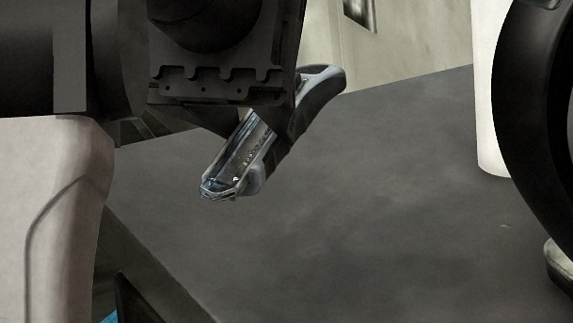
Between the point at (x=469, y=304) and the point at (x=194, y=173), which is further from where the shot was taken?
A. the point at (x=469, y=304)
B. the point at (x=194, y=173)
-> B
what is distance of the point at (x=233, y=5) to the camera
A. 1.28 m
B. 2.28 m
-> A
What distance is the point at (x=29, y=90) from the camera at?
A. 0.28 m
B. 0.91 m
C. 1.65 m
D. 0.51 m
-> B
Please compute the straight-line distance between the point at (x=226, y=265) and the point at (x=194, y=173).
A. 0.25 m
B. 0.14 m
-> B
What's nearer the camera in this picture, the point at (x=226, y=265) or the point at (x=93, y=17)?
A. the point at (x=93, y=17)
B. the point at (x=226, y=265)
-> A
How far is the point at (x=389, y=318) from where the picture was taken?
A. 2.08 m
B. 1.33 m
C. 0.85 m
-> B
